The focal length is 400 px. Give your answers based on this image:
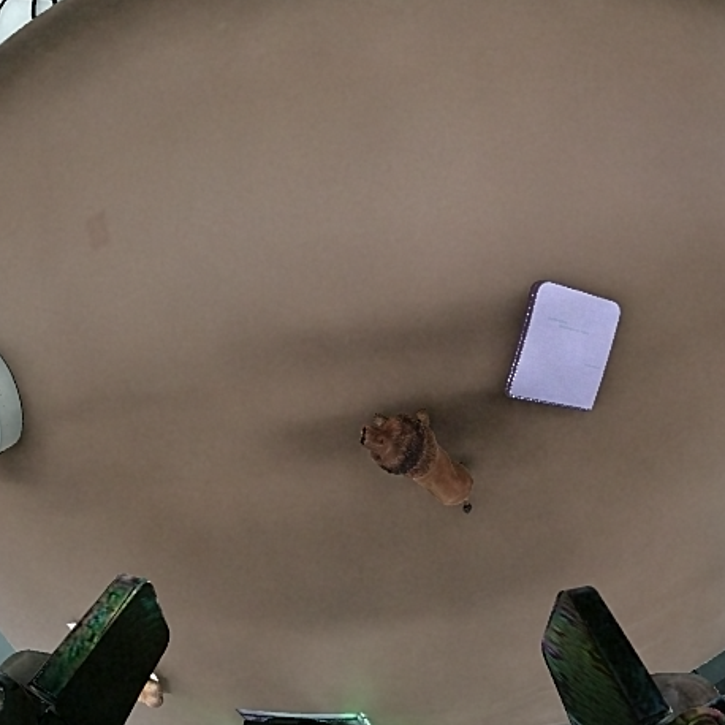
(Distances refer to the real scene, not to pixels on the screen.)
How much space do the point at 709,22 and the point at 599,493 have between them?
0.507m

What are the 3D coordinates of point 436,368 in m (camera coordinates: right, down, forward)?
(0.053, 0.004, 0.282)

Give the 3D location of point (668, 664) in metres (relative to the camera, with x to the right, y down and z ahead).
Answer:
(0.522, 0.556, 0.408)

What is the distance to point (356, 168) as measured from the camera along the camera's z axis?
0.249 m

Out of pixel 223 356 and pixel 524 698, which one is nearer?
pixel 223 356

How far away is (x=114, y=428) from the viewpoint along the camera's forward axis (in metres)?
0.306

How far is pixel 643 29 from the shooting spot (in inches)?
7.86

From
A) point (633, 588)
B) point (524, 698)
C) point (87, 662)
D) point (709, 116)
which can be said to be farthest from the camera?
point (524, 698)

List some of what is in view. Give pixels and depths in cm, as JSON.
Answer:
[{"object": "lavender rectangular slab", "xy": [561, 377], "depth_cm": 26.5}, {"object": "lion statue", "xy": [420, 451], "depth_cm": 22.4}]

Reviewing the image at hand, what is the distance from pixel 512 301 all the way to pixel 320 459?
187mm

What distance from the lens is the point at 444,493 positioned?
0.817 feet

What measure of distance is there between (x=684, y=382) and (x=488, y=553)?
0.787ft

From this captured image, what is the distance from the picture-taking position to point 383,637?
358mm

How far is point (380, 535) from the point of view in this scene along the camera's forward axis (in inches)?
12.62

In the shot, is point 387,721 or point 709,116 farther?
point 387,721

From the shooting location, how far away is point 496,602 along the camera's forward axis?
342 millimetres

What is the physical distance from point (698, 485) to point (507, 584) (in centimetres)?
23.6

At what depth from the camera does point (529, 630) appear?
1.171ft
